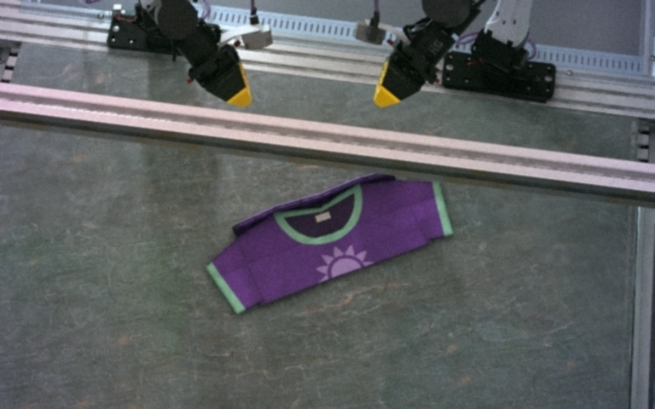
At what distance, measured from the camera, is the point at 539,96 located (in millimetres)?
2442

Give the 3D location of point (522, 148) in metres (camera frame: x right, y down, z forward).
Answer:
(0.174, -0.050, 1.231)

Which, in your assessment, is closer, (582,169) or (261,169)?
(582,169)

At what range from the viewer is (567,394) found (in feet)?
7.153

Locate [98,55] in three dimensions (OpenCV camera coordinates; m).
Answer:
(-0.413, -0.269, 2.493)

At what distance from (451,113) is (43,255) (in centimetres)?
74.7

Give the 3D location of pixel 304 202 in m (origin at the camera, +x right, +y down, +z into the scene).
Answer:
(-0.037, -0.004, 2.271)

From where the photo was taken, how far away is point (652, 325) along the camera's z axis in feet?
7.532

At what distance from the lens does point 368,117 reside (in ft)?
7.973

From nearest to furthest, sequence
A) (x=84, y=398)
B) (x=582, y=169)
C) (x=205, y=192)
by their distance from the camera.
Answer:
1. (x=582, y=169)
2. (x=84, y=398)
3. (x=205, y=192)

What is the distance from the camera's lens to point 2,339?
2.225 metres

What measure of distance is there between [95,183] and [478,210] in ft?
2.150

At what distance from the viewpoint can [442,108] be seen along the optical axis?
243.9 cm

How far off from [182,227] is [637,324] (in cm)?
77.0

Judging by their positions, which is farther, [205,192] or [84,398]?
[205,192]

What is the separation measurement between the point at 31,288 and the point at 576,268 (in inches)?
35.42

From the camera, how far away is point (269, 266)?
2278mm

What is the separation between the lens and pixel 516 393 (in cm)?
218.1

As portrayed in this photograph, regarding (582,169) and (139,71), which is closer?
(582,169)

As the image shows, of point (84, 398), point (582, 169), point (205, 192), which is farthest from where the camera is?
point (205, 192)

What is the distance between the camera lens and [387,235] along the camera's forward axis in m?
2.306

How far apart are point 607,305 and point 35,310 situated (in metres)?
0.934

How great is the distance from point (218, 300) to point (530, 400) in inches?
20.72
